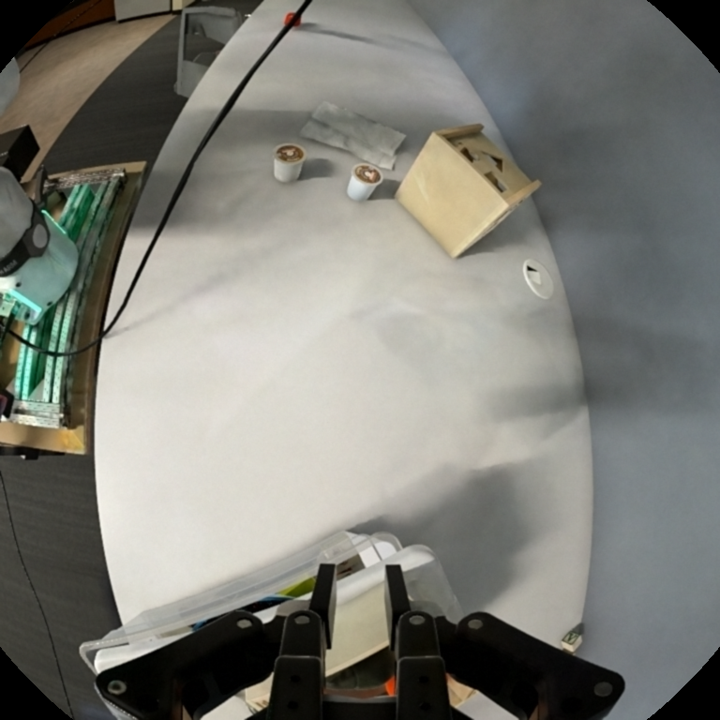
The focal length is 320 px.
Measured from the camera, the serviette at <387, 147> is 48.3 cm away.
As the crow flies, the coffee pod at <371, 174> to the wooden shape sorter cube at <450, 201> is 11.9 cm.
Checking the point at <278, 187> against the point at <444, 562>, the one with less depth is the point at <444, 562>.
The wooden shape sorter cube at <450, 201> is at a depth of 39.4 cm.
